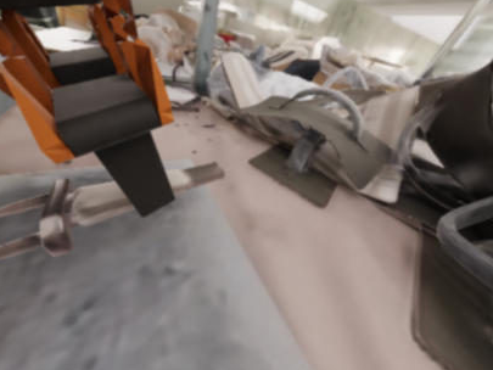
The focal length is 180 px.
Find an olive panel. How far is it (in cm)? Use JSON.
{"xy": [365, 150], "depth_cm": 26.5}
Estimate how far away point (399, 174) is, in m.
0.259
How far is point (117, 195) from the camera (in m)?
0.103
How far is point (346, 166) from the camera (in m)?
0.247
